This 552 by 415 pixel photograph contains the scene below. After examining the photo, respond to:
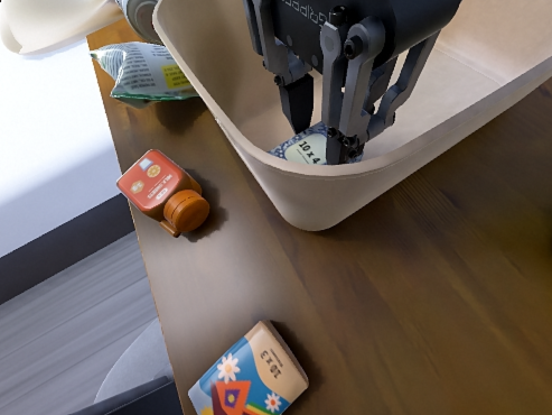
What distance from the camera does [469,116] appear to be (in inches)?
3.01

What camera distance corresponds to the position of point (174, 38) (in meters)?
0.158

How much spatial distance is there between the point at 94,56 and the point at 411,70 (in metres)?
0.335

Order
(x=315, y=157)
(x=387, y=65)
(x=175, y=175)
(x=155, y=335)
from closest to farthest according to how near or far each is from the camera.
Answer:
(x=387, y=65)
(x=315, y=157)
(x=175, y=175)
(x=155, y=335)

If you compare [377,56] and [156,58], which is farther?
[156,58]

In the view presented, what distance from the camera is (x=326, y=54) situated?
0.248 ft

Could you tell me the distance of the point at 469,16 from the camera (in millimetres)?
222

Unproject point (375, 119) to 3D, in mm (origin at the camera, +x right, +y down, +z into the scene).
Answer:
(47, -42, 100)

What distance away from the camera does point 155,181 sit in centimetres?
19.3

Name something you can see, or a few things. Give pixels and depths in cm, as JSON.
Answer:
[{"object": "colourful pocket tissue pack", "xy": [260, 381], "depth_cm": 13.5}, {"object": "orange square bottle", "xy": [141, 184], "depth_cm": 19.4}]

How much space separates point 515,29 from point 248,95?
26.5 cm

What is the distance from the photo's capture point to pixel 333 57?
0.073 metres

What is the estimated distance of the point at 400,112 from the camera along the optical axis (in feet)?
0.737

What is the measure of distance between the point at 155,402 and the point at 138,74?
556 mm

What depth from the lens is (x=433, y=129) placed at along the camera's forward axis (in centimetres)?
7.6

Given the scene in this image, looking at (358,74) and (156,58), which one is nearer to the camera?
(358,74)

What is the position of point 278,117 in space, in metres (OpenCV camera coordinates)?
(0.003, -0.106, 0.249)

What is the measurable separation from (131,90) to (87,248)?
1143 mm
